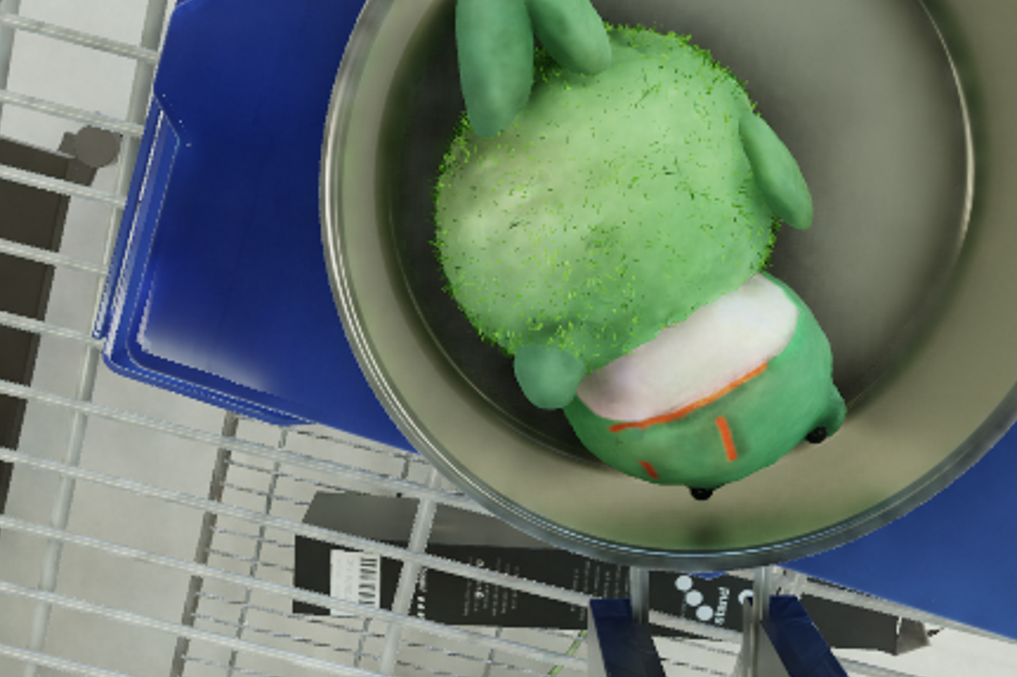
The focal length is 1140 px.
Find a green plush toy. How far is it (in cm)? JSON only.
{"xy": [645, 218], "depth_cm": 13.7}
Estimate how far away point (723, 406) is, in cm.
14.4
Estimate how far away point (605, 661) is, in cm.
14.5
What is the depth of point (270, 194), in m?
0.176
